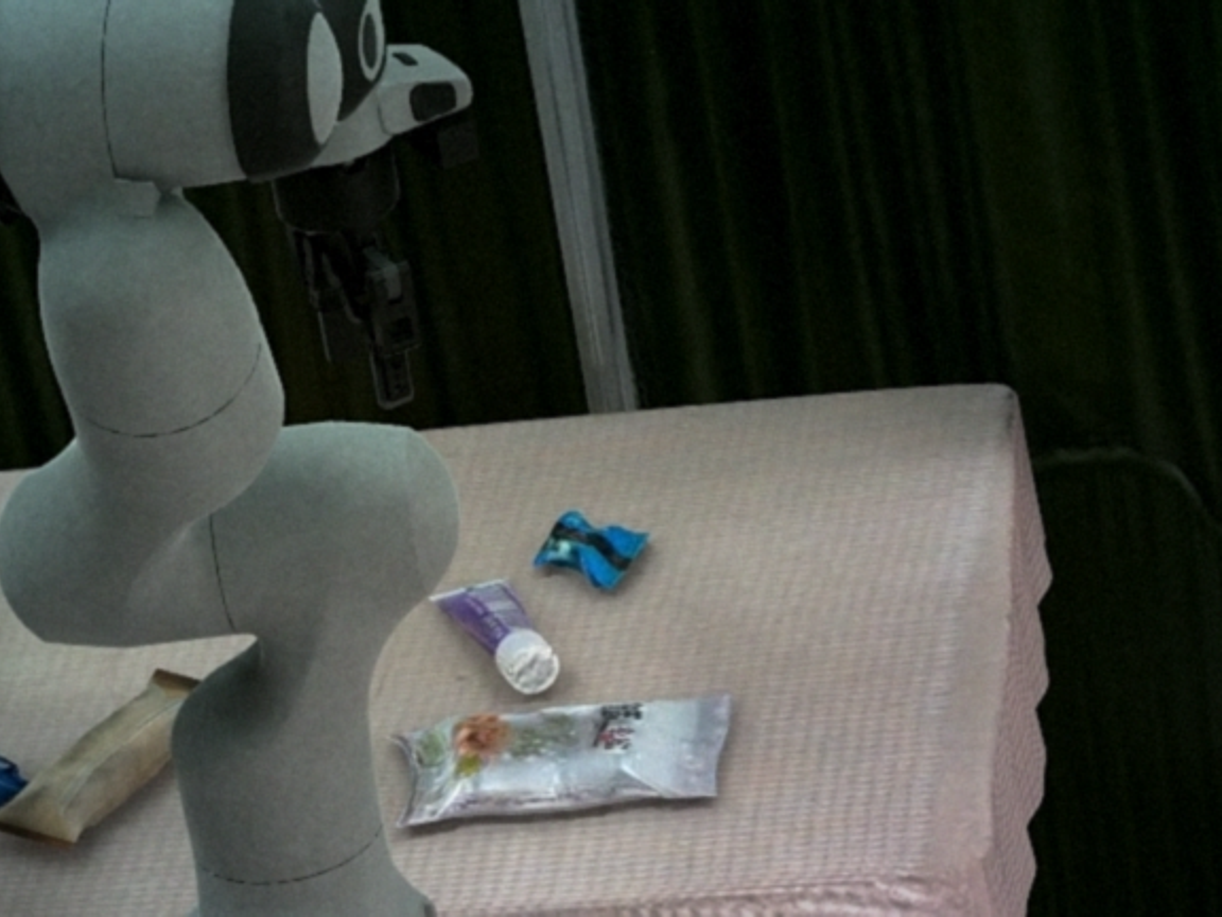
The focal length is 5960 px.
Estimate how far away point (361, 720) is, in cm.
331.3
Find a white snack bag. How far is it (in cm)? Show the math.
Location: (561, 771)
Edge pixels: (411, 773), (723, 742)
Size in the image = √((723 − 411)² + (773 − 742)²) = 314 px
Actual size ≈ 19.4 cm
Distance = focal length × actual size / size in the image = 5960 × 19.4 / 314 = 368.2 cm
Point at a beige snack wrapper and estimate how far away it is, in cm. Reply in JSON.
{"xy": [62, 788], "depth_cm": 369.5}
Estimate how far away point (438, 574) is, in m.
3.252
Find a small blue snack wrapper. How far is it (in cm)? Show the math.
Location: (603, 563)
Edge pixels: (549, 535), (632, 564)
Size in the image = √((632 − 549)² + (564 − 535)²) = 88 px
Actual size ≈ 6.0 cm
Distance = focal length × actual size / size in the image = 5960 × 6.0 / 88 = 406.4 cm
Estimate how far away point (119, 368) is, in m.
3.042
